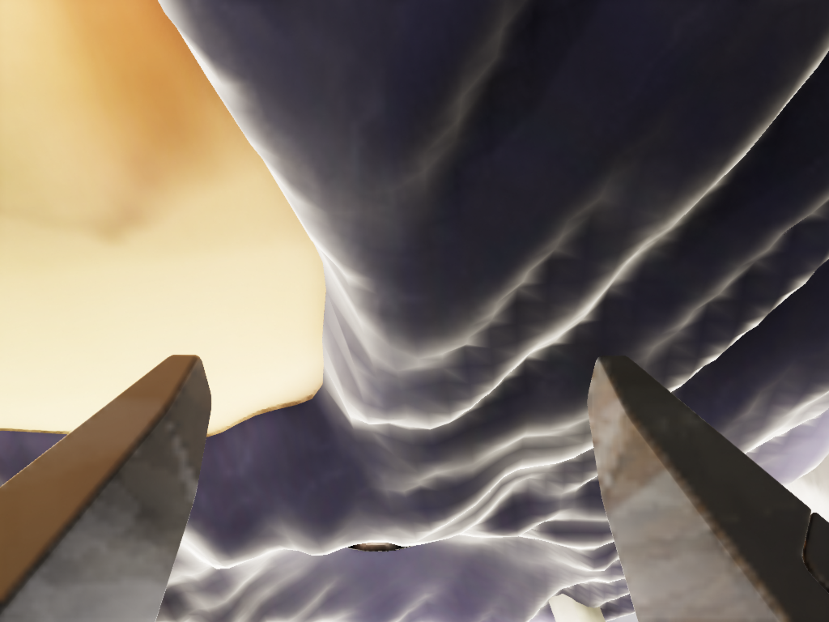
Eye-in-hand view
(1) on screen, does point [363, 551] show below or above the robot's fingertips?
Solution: Below
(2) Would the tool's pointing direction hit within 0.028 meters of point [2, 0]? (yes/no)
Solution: No
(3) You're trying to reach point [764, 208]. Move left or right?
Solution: Right
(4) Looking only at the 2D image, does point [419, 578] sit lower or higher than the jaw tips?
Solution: Lower
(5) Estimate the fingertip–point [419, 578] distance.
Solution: ~0.228 meters
